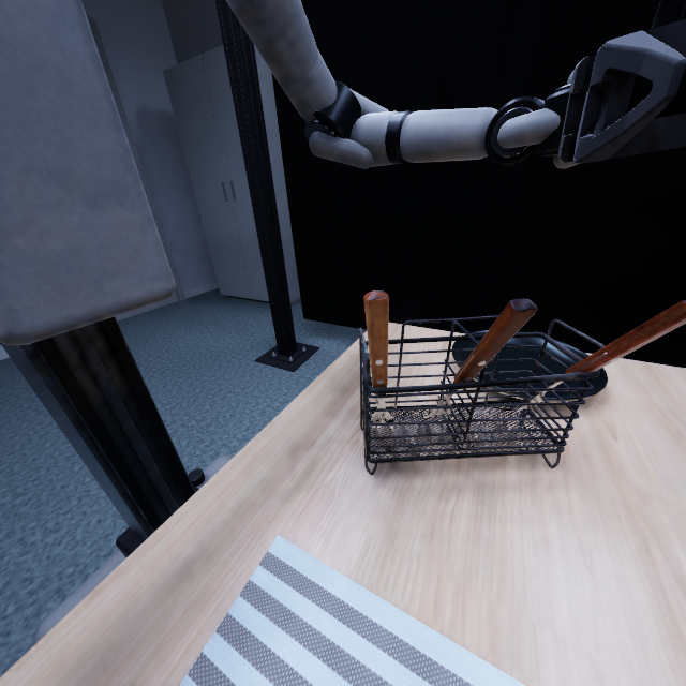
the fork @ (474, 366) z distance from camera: 22 cm.
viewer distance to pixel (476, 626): 19 cm.
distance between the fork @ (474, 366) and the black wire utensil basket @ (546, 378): 7 cm.
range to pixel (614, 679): 17 cm.
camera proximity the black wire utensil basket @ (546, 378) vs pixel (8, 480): The black wire utensil basket @ (546, 378).
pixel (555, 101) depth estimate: 27 cm.
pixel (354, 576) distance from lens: 22 cm.
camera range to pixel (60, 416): 40 cm.
